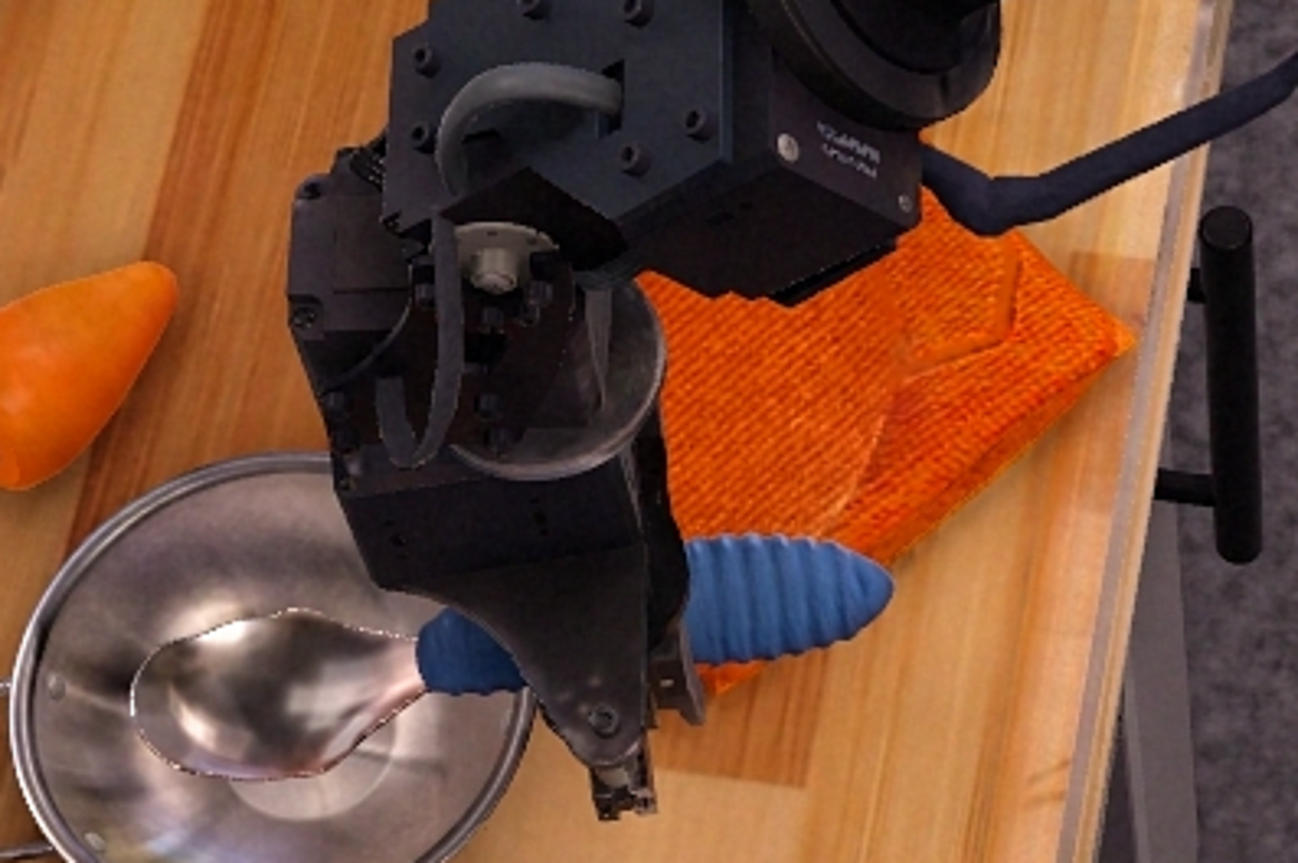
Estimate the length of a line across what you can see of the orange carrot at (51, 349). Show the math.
Real size ~ 2.9 cm
Opposite edges: (7, 304), (113, 411)
Size in the image = sqrt((113 - 7)**2 + (411 - 304)**2) = 151 px
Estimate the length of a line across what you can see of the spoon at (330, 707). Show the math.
Real size ~ 2.9 cm
Opposite edges: (311, 611), (342, 761)
Size in the image = sqrt((342 - 311)**2 + (761 - 611)**2) = 153 px
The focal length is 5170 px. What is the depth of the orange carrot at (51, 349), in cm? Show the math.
Distance = focal length * real size / size in the image = 5170 * 2.9 / 151 = 99.3 cm
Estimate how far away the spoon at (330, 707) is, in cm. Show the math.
Distance = focal length * real size / size in the image = 5170 * 2.9 / 153 = 98.0 cm
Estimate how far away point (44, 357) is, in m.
0.981
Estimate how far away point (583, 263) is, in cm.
75.3
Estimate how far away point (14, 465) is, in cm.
98.3
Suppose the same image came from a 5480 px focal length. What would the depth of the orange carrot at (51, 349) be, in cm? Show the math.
Distance = focal length * real size / size in the image = 5480 * 2.9 / 151 = 105.2 cm
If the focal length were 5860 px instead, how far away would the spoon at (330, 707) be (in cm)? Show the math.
Distance = focal length * real size / size in the image = 5860 * 2.9 / 153 = 111.1 cm
